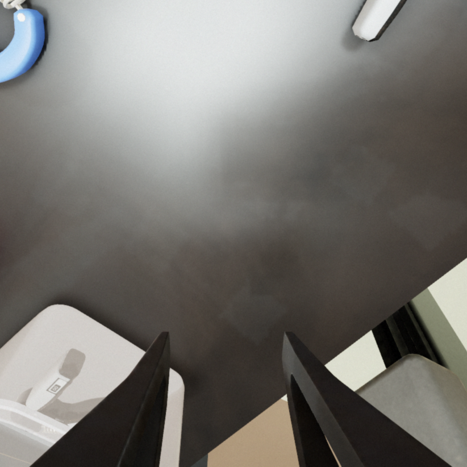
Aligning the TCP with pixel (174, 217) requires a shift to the left.
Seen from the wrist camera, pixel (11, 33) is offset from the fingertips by five inches left.
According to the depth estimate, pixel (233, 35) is nine inches from the camera.
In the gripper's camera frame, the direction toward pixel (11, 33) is up.
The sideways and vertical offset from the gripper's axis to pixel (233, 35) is zero inches right and four inches up.
